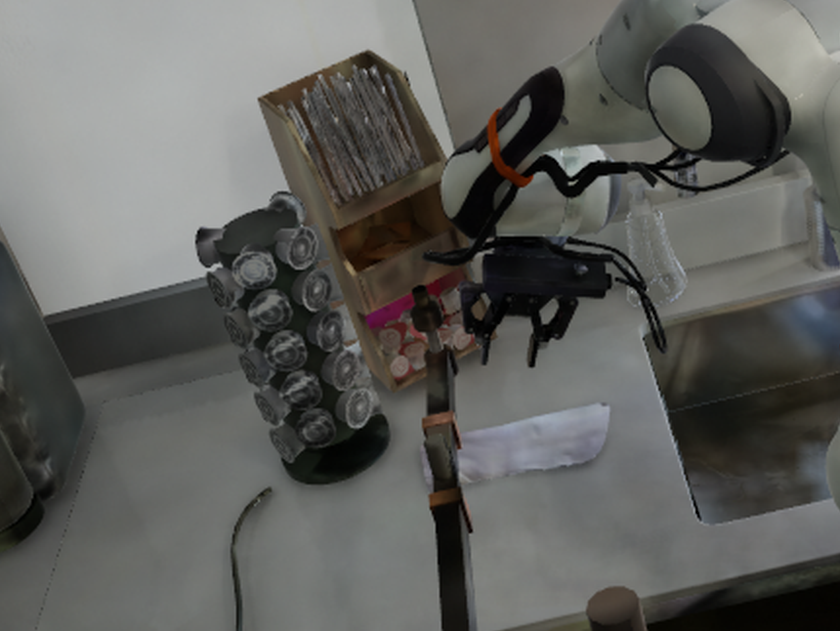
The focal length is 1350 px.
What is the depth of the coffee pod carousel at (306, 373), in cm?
171.7
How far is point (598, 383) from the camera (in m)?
1.754
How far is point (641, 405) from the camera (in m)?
1.695
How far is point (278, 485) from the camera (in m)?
1.733
